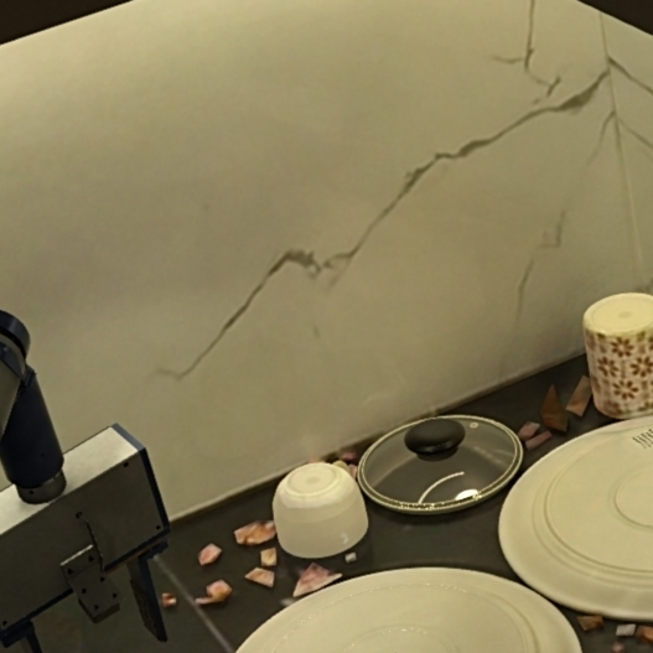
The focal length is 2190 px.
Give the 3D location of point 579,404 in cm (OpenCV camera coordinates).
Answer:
(24.2, 7.5, 211.6)

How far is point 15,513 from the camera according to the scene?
61.36 inches

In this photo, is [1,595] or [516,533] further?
[516,533]

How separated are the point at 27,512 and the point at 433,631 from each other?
423mm

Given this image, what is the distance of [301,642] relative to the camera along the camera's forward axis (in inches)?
72.81

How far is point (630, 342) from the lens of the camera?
6.697ft

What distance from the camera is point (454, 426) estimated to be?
205.2 centimetres

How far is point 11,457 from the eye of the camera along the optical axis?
5.024 feet

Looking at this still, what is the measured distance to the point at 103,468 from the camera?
1579 mm

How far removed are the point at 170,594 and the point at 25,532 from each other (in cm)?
43.3

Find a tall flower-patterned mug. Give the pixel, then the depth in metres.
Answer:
[628, 373], 2.058 metres

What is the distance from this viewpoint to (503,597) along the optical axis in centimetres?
186.0

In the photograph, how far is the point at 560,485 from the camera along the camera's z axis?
6.497 feet

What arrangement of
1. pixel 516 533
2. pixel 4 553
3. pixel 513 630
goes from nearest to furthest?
pixel 4 553
pixel 513 630
pixel 516 533

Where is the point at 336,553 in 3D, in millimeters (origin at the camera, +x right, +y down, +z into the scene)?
(9, 204, 1982)

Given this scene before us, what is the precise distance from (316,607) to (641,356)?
0.402 metres

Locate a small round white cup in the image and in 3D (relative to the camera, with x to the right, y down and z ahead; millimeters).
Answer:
(324, 499), at (-2, 155, 1968)

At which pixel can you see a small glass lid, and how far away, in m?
(425, 461), 2.043 m

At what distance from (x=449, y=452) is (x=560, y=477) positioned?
11.3 centimetres

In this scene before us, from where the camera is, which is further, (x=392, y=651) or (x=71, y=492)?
(x=392, y=651)
